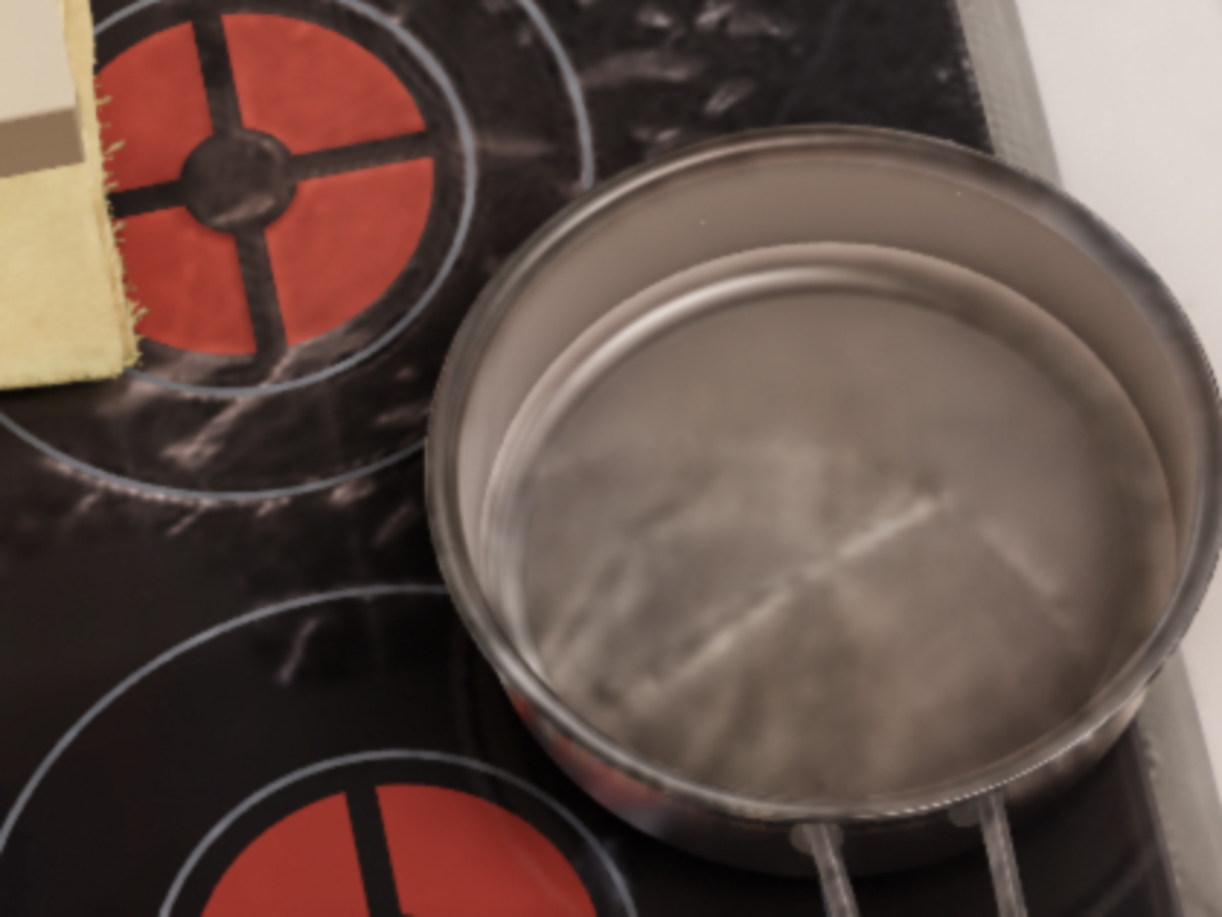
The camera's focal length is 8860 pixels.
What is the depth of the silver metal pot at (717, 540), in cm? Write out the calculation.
Physical span: about 9.8 cm
Edge pixels: (477, 297), (1152, 680)
Span in pixels = sqrt((1152 - 477)^2 + (680 - 297)^2) = 776 px
Distance from the camera = focal length * physical span / span in pixels = 8860 * 9.8 / 776 = 111.9 cm
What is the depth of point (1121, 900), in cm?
109.3
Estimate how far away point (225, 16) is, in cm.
116.0
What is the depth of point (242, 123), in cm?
115.3
